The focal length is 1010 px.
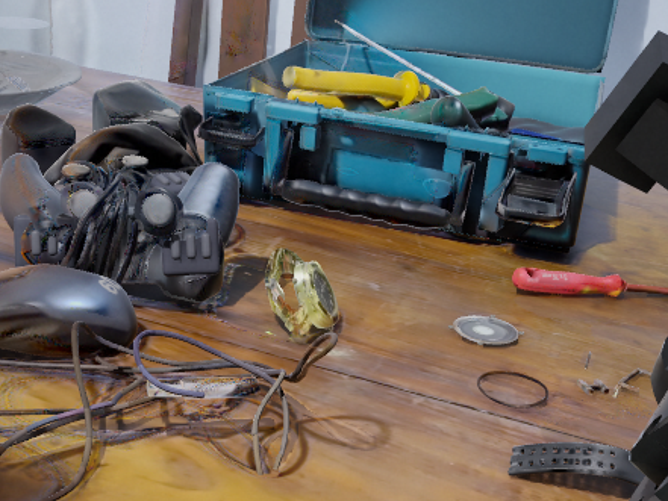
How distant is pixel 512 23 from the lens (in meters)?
1.054

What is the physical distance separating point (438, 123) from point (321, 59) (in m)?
0.336

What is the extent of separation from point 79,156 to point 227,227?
0.156 meters

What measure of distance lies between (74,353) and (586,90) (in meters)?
0.691

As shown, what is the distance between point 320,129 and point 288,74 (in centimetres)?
8.0

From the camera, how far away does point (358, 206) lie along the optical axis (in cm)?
81.6

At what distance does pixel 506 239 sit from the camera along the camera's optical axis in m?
0.818

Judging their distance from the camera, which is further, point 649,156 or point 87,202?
point 87,202

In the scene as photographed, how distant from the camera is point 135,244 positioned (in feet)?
2.040

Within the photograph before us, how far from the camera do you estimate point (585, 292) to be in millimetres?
725

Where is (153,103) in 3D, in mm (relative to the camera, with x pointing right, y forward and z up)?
(-154, 861, 125)

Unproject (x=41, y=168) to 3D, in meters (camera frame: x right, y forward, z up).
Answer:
(-0.243, 0.837, 0.068)

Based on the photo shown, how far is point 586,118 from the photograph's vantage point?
40.98 inches

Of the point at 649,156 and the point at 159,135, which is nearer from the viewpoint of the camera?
the point at 649,156

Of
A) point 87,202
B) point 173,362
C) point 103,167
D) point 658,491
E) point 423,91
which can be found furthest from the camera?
point 423,91

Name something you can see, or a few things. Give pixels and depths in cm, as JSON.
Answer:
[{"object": "gold wristwatch", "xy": [314, 308], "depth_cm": 61.5}, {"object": "black game controller", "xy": [127, 241], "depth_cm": 62.6}, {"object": "computer mouse", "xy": [3, 315], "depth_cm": 55.0}, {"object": "red screwdriver", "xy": [573, 279], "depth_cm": 71.9}]

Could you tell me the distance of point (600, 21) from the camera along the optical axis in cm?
103.2

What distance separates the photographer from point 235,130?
2.715ft
